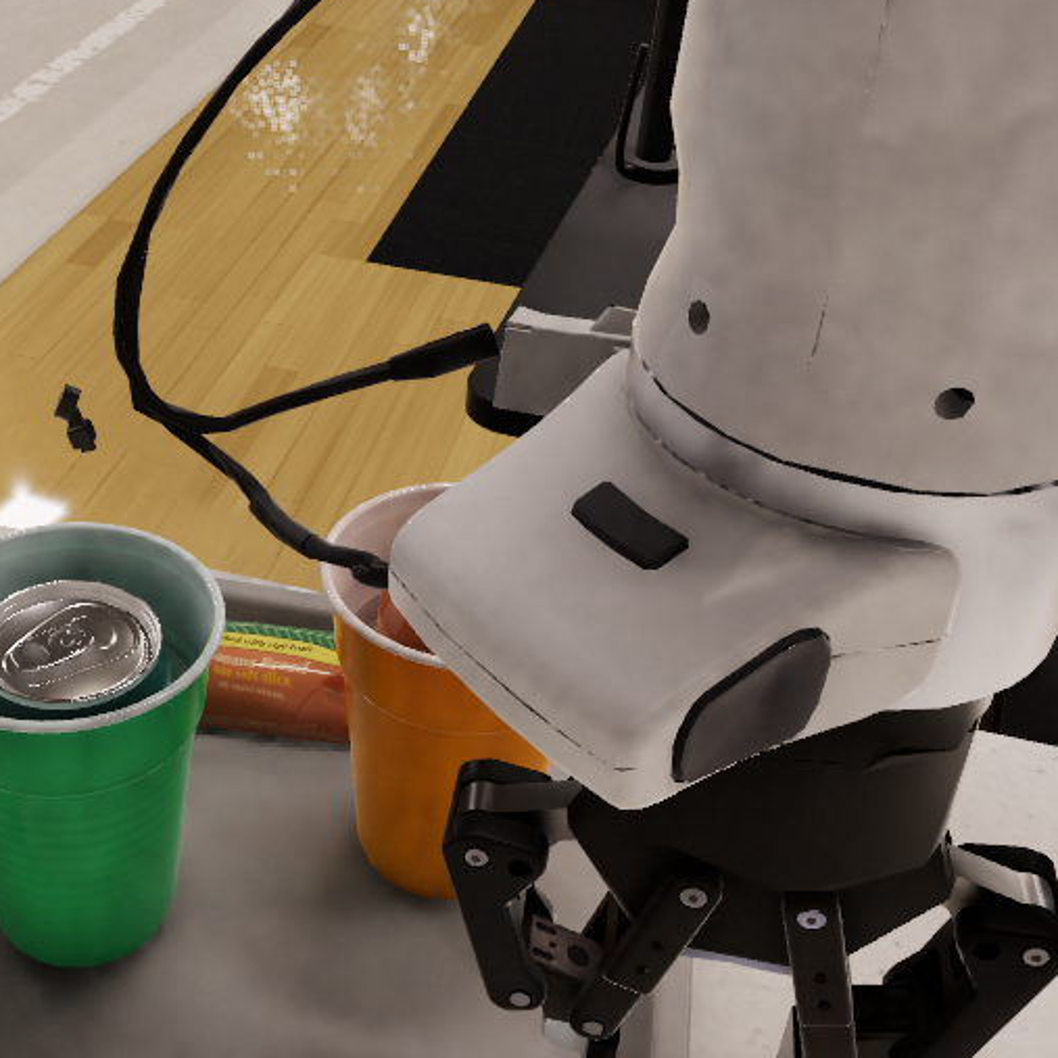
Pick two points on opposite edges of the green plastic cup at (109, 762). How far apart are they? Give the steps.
Real span ≈ 13.0 cm
Edges: (24, 528), (165, 913)
Span in pixels = √((165 − 24)² + (913 − 528)²) = 410 px
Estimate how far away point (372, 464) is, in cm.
230.5
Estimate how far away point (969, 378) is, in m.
0.237
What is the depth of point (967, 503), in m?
0.246
